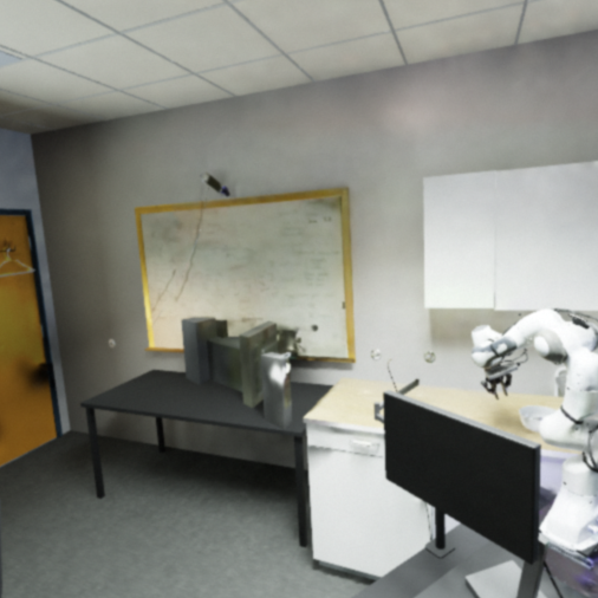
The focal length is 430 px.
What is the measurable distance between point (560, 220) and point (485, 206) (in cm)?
37.4

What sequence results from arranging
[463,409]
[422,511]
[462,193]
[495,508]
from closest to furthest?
[495,508], [422,511], [463,409], [462,193]

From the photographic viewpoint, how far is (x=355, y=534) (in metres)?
2.244

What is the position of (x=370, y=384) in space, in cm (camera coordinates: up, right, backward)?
(-52.7, 44.0, -266.7)

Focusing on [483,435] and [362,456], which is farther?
[362,456]

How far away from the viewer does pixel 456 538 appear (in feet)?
5.071

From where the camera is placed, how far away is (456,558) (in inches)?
57.19

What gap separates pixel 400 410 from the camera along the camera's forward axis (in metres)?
1.329

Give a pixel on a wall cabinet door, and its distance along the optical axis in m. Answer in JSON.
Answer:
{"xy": [457, 267], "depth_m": 2.473}

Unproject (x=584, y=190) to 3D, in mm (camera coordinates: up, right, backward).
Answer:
(545, 1441, -2190)

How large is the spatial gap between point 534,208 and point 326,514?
1952 millimetres

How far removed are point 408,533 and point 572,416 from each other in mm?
1094

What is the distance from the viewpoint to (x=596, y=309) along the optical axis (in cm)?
226.1

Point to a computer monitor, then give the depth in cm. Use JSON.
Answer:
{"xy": [472, 480], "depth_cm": 114.3}

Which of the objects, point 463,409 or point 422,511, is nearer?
point 422,511

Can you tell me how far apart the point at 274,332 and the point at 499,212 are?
163.9 centimetres

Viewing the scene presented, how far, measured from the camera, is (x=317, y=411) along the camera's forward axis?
7.553 feet

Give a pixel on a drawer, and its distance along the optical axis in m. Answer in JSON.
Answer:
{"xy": [359, 440], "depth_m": 2.151}

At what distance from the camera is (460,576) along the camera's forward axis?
4.127ft

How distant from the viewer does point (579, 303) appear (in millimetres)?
2283
